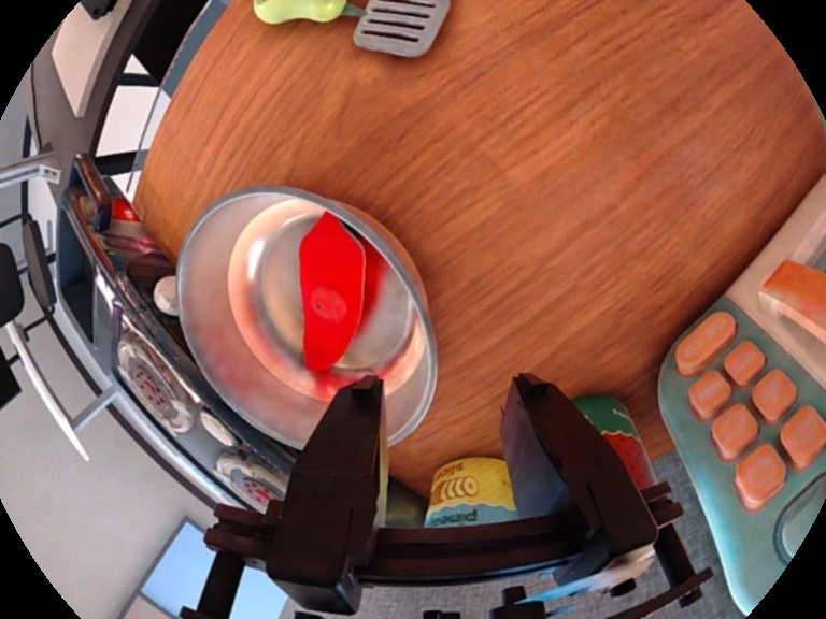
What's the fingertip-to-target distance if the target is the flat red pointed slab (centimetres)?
I'd put it at 7.7cm.
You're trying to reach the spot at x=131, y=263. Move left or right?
My answer: left.
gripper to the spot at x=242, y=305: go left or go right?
It's left for the spot at x=242, y=305.
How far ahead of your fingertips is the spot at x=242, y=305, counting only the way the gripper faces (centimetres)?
7.4cm or so.
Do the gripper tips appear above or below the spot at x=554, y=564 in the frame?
In the frame, the gripper tips are above the spot at x=554, y=564.
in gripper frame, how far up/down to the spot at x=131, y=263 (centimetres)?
The gripper should go 3.0cm up.
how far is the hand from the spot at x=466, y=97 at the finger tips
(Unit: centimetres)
About 11.3cm straight-line.
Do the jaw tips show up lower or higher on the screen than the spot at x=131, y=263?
In the picture, the jaw tips appear lower than the spot at x=131, y=263.
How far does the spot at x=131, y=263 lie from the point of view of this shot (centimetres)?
That's 13.5cm.
